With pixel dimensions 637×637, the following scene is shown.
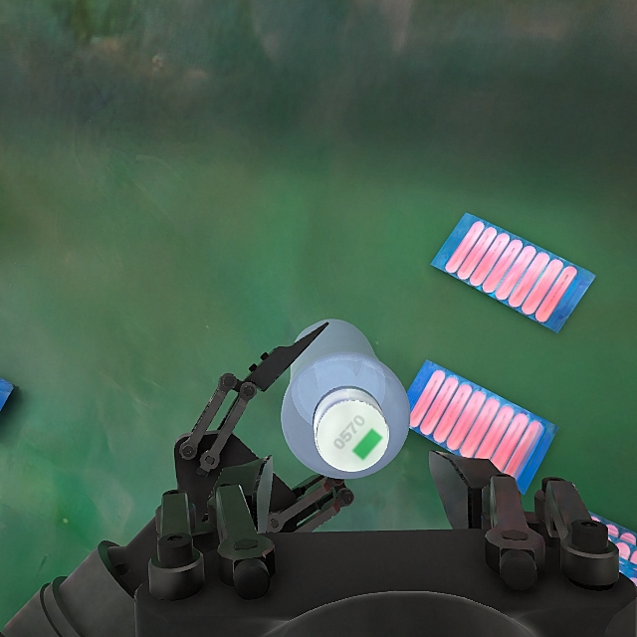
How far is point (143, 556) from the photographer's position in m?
0.336

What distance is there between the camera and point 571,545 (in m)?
0.114

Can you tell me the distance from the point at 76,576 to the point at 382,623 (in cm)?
30.0

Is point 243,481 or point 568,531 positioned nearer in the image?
point 568,531

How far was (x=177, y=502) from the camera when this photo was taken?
5.62 inches

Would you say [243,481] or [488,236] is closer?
[243,481]

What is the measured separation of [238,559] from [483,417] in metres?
0.395

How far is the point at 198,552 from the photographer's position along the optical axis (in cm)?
11.6

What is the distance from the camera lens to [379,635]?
0.078 metres

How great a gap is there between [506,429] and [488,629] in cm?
41.2

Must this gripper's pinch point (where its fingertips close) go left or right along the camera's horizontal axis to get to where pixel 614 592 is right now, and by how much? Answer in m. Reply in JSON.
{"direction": "right", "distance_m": 0.041}

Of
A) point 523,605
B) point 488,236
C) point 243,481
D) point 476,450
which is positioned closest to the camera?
point 523,605

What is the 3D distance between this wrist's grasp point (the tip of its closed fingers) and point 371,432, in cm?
3.3

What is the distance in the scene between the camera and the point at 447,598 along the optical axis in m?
0.087

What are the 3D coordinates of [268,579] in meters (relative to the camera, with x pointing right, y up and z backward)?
(-0.009, -0.047, -0.111)

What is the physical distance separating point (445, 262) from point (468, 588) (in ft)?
1.407

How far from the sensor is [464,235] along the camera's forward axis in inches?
20.63

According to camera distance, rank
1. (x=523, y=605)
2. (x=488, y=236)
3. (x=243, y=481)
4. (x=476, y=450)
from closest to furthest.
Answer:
1. (x=523, y=605)
2. (x=243, y=481)
3. (x=476, y=450)
4. (x=488, y=236)

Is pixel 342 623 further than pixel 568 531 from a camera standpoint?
No

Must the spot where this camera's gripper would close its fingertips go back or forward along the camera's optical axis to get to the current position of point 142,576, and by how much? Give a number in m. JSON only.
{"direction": "forward", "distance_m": 0.101}

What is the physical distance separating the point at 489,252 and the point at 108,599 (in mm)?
375

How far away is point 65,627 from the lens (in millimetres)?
307

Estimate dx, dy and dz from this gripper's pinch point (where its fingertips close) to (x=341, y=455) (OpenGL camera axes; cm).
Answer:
(-0.2, -0.5, -3.2)

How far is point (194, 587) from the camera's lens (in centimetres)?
11.2

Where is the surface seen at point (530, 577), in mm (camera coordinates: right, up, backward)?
(38, -46, -110)

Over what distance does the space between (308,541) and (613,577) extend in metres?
0.060

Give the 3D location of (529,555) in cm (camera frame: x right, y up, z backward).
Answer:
(3.8, -4.3, -11.2)
